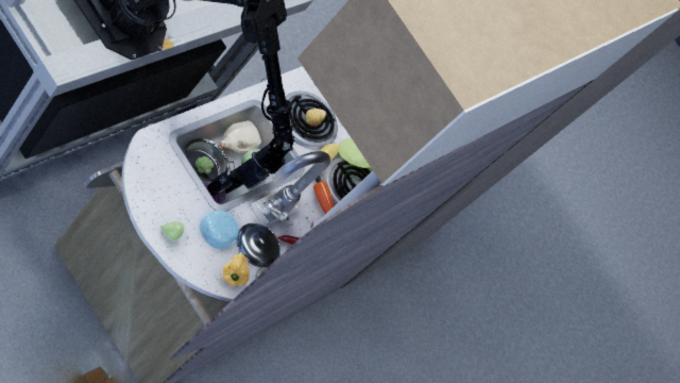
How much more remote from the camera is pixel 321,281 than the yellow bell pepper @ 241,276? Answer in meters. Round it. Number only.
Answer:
0.5
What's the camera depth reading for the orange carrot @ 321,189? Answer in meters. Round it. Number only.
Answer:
2.7
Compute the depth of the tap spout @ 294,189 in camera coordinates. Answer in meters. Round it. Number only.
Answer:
2.6
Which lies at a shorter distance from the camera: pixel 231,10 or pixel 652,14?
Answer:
pixel 652,14
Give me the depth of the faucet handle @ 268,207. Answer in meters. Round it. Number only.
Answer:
2.6
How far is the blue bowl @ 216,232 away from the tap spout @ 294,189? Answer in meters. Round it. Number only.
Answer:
0.2
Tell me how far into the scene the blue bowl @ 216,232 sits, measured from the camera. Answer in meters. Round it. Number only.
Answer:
2.6
